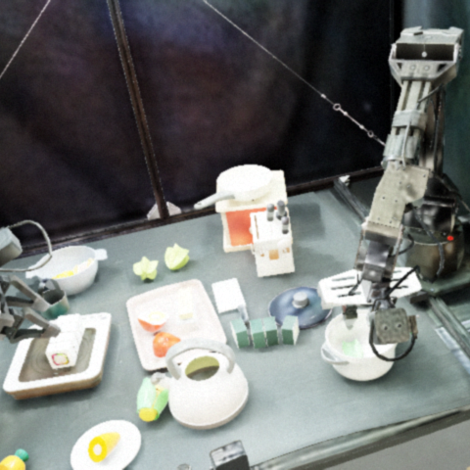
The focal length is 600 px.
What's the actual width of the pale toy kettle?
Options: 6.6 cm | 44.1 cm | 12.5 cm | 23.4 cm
12.5 cm
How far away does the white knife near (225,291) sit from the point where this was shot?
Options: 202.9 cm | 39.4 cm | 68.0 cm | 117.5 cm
117.5 cm
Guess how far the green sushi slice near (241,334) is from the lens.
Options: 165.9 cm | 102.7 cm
102.7 cm
